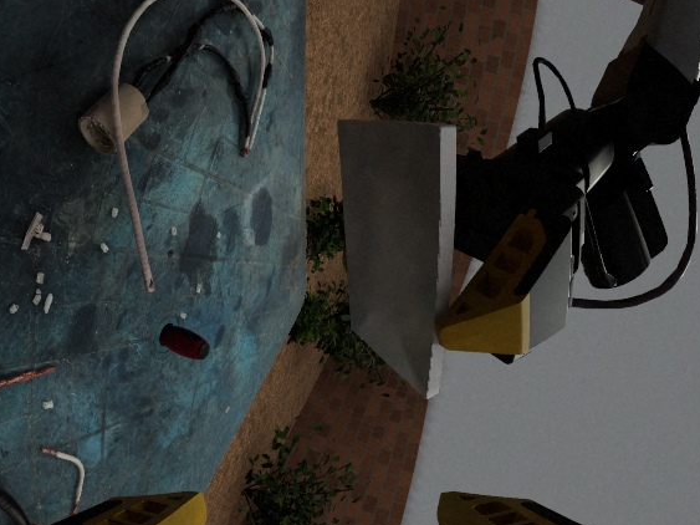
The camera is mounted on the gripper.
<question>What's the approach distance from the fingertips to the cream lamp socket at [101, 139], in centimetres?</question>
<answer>The cream lamp socket at [101, 139]: 10.6 cm.</answer>
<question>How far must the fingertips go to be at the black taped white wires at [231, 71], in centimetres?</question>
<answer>It's 37.8 cm.</answer>
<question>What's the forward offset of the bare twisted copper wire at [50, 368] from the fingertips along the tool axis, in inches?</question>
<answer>About 3.7 in, forward only.</answer>
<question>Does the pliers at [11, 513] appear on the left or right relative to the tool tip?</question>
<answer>Going by the photo, left.</answer>
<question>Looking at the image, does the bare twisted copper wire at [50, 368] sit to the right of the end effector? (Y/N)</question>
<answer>N</answer>
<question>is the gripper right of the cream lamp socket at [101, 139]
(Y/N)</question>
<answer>Y</answer>
